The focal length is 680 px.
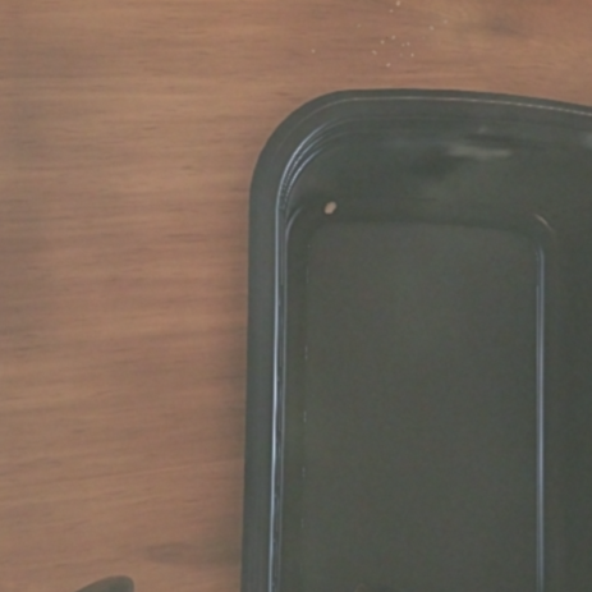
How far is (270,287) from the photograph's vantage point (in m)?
0.17

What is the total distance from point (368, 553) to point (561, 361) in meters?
0.10

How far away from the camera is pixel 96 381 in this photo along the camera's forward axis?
8.46 inches

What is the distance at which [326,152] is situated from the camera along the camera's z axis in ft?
0.64

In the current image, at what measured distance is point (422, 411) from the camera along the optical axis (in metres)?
0.24

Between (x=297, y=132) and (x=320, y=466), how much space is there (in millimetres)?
113

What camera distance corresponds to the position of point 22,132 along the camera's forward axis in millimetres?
209

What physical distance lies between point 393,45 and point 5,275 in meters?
0.15

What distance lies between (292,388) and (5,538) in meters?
0.10

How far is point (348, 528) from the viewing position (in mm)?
233

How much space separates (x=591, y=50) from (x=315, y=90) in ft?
0.37

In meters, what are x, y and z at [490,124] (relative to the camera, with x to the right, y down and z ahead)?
(0.055, -0.049, 0.196)

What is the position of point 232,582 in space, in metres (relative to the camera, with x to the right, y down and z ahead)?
(-0.021, 0.093, 0.226)

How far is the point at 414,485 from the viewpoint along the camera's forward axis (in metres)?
0.24

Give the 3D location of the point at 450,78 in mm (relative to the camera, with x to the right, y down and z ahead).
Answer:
(56, -79, 248)

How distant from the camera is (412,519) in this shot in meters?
0.24

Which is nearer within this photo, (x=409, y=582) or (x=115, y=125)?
(x=115, y=125)

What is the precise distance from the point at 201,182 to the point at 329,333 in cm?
6.6

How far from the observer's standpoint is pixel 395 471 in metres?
0.24

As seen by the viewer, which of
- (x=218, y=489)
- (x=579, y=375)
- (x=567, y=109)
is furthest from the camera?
(x=579, y=375)

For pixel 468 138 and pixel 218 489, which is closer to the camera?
pixel 468 138

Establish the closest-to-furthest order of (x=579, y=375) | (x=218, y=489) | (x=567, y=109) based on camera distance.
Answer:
1. (x=567, y=109)
2. (x=218, y=489)
3. (x=579, y=375)

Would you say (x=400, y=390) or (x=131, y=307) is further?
(x=400, y=390)
